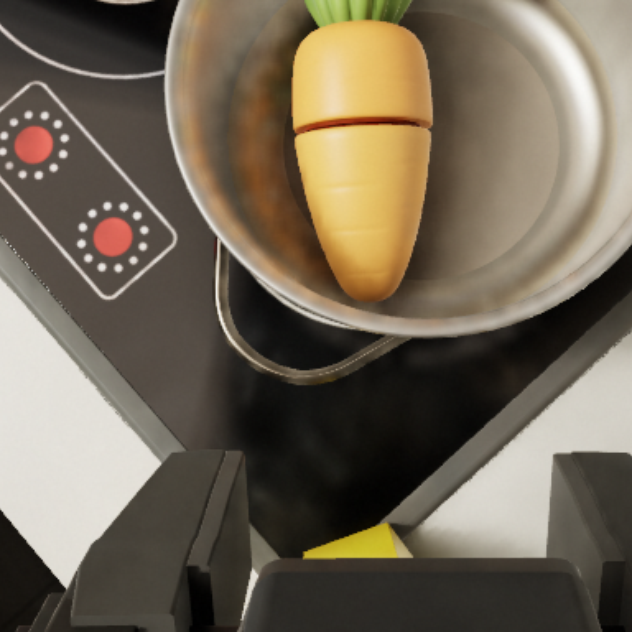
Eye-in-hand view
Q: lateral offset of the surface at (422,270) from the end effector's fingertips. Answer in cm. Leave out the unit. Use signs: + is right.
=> +0.9
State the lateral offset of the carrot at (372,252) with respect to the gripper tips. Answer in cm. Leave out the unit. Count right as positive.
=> -0.5
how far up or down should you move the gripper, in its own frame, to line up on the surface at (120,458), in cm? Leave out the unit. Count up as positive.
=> -4.6
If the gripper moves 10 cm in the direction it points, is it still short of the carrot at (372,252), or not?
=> nope
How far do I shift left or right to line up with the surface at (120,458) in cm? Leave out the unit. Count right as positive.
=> -7.8
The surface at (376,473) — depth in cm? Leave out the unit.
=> 23.9
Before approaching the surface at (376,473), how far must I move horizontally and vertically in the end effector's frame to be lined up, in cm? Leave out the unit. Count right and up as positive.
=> (-0.5, -4.7)
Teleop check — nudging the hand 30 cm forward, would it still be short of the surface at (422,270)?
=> nope
